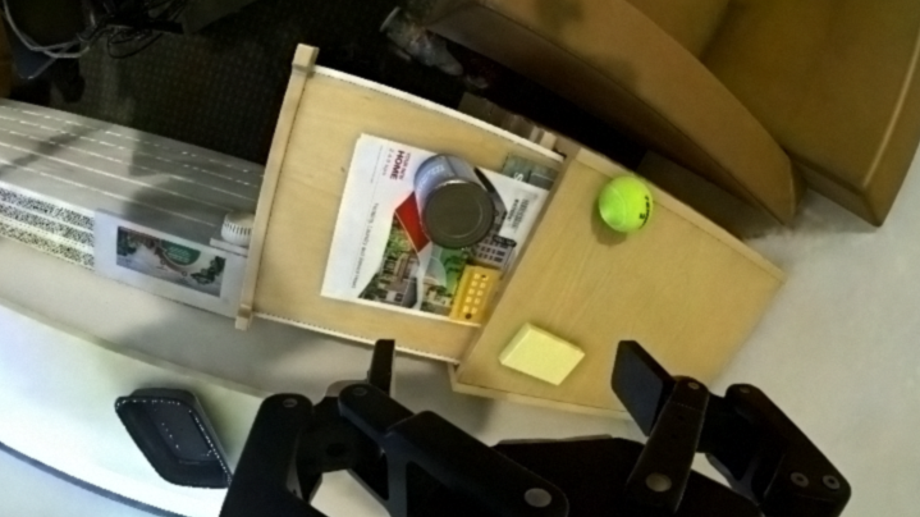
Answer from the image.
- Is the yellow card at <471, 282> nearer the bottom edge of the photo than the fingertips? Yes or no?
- No.
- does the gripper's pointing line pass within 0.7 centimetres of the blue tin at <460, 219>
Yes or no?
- No.
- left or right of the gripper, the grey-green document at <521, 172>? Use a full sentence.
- From the hand's current position, the grey-green document at <521, 172> is to the right.
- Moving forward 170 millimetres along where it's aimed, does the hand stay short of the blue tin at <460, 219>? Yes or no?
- Yes.
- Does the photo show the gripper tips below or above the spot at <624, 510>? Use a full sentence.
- In the photo, the gripper tips are above the spot at <624, 510>.
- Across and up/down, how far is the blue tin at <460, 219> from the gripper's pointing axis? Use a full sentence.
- In the gripper frame, pointing the fingers straight at the blue tin at <460, 219> calls for a shift of 0.001 metres right and 0.018 metres up.
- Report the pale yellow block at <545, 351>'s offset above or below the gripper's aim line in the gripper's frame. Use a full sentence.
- The up/down offset of the pale yellow block at <545, 351> from the tool axis, in the tool frame, is 0.185 metres down.
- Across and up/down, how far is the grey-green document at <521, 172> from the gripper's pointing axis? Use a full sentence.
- The in-plane displacement from the gripper axis to the grey-green document at <521, 172> amounts to 0.085 metres right and 0.064 metres up.
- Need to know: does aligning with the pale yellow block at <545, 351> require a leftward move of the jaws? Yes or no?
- No.
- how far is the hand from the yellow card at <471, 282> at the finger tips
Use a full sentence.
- Distance from the claw tips to the yellow card at <471, 282> is estimated at 0.406 metres.
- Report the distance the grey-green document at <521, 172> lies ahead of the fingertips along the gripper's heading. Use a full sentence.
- The approach depth from the fingertips to the grey-green document at <521, 172> is about 0.366 metres.
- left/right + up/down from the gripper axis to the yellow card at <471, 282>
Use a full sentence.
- The sideways and vertical offset from the gripper's axis to the yellow card at <471, 282> is 0.029 metres right and 0.086 metres down.
